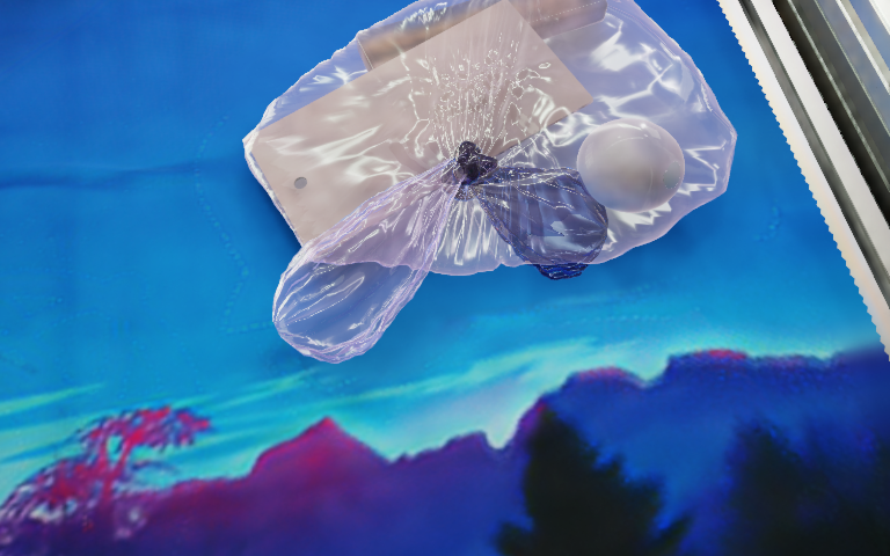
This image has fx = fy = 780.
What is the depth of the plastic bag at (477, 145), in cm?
46.0
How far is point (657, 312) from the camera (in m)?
0.454
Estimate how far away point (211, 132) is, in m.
0.516
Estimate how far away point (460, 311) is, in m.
0.456
